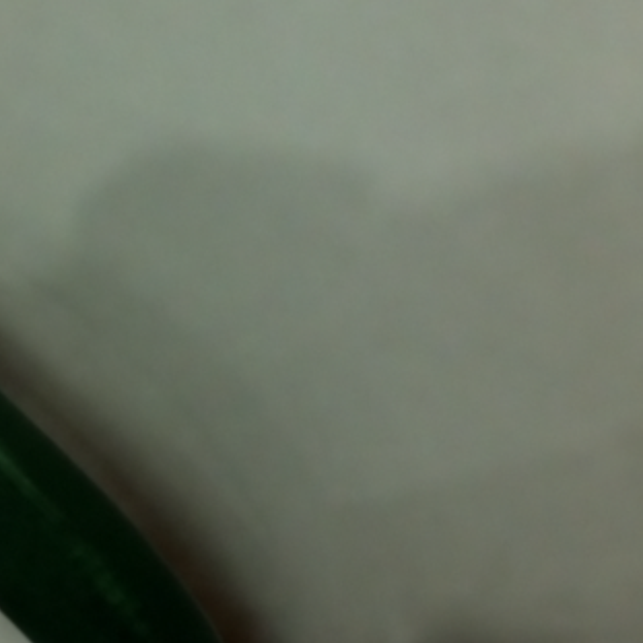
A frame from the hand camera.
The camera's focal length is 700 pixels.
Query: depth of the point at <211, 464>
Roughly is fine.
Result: 6 cm
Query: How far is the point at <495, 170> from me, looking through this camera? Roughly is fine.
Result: 4 cm
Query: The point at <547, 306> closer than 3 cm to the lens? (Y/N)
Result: N
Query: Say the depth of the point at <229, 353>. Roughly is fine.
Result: 5 cm
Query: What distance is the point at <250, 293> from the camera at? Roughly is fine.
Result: 5 cm
